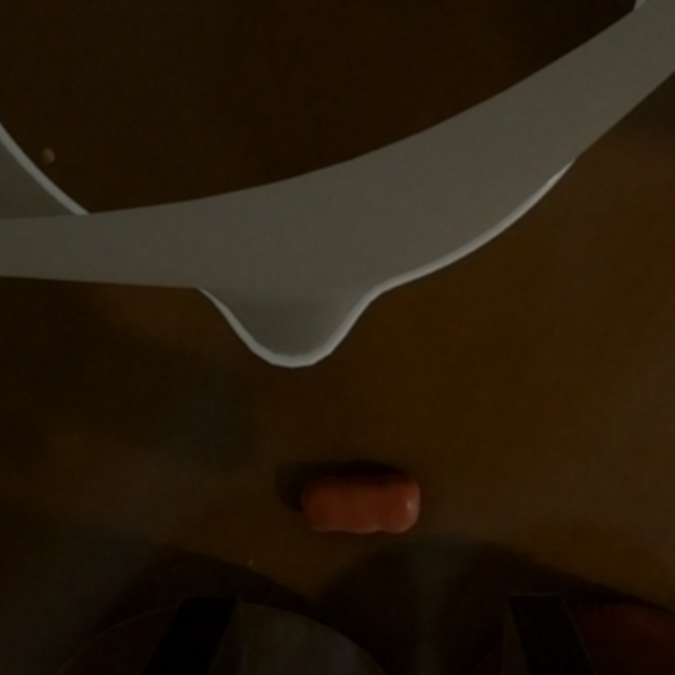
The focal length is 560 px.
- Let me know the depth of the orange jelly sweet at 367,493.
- 0.111 m
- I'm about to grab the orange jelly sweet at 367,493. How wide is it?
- 0.011 m
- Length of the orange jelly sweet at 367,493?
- 0.023 m
